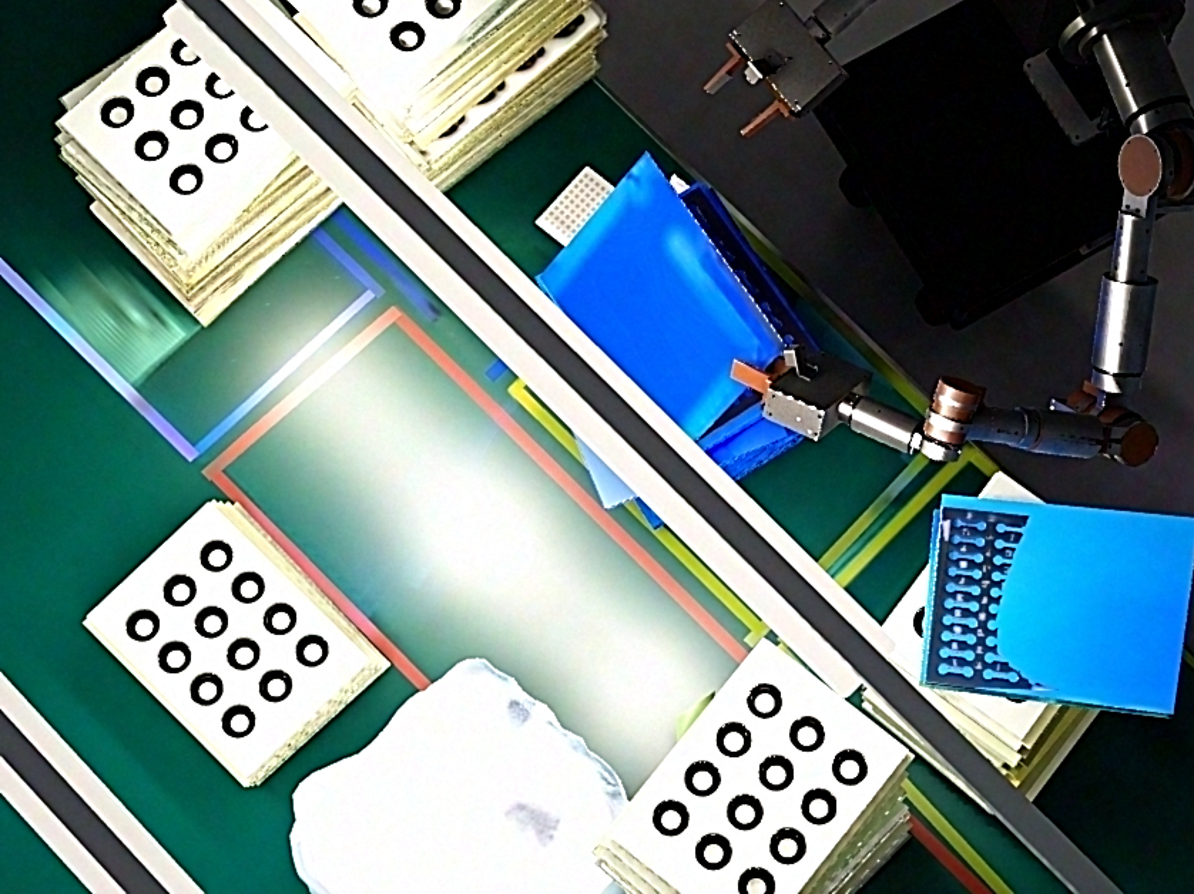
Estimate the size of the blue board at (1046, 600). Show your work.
Real span ≈ 34.2 cm
Edge pixels: (927, 586), (1186, 618)
Span in the image = √((1186 - 927)² + (618 - 586)²) = 261 px
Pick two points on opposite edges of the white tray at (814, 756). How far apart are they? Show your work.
Real span ≈ 24.7 cm
Edge pixels: (685, 736), (836, 856)
Span in the image = √((836 - 685)² + (856 - 736)²) = 193 px
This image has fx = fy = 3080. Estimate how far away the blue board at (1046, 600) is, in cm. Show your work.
Depth = focal length · real span / span in the image = 3080 · 34.2 / 261 = 403.6 cm
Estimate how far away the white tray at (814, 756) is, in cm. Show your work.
Depth = focal length · real span / span in the image = 3080 · 24.7 / 193 = 394.2 cm
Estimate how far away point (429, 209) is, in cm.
372.9
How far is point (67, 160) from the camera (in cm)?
433.4
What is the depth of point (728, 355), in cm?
409.5
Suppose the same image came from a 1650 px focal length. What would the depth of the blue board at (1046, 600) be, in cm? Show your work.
Depth = focal length · real span / span in the image = 1650 · 34.2 / 261 = 216.2 cm
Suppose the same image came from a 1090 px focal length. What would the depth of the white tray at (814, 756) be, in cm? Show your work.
Depth = focal length · real span / span in the image = 1090 · 24.7 / 193 = 139.5 cm
